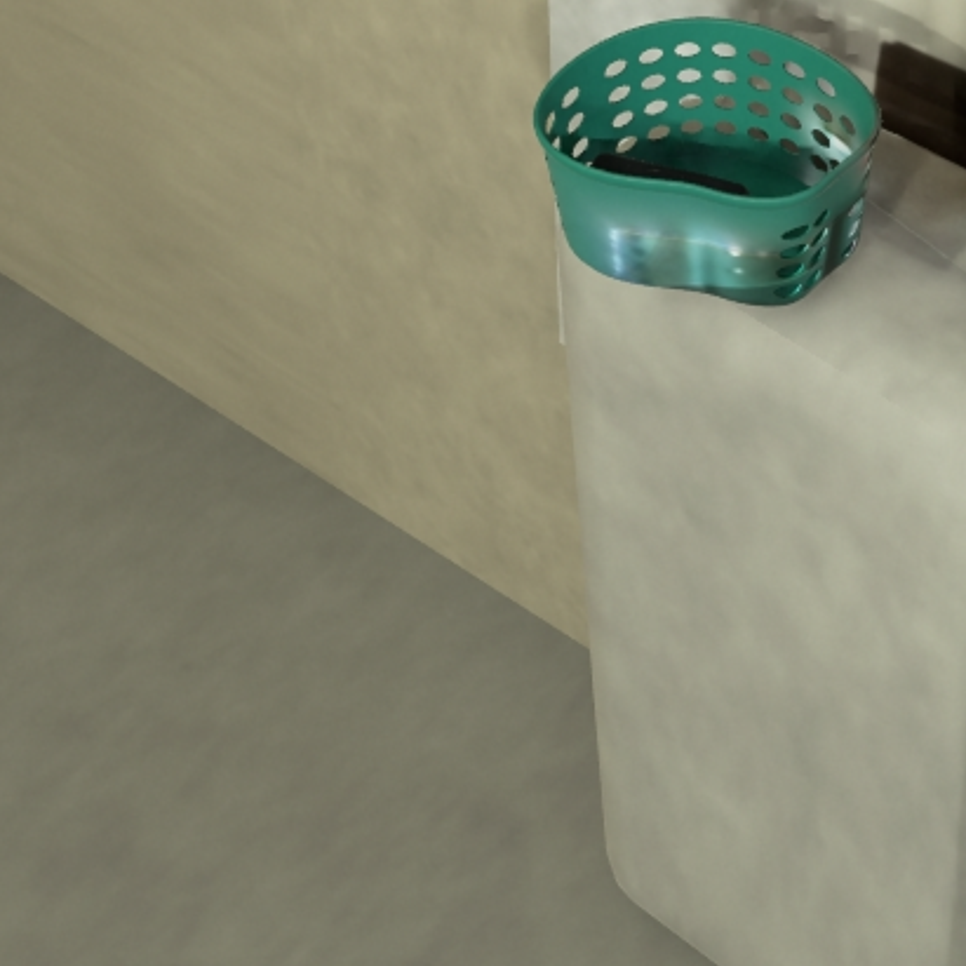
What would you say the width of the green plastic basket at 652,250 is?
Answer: Roughly 21 cm.
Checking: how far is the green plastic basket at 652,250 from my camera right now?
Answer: Roughly 167 cm.
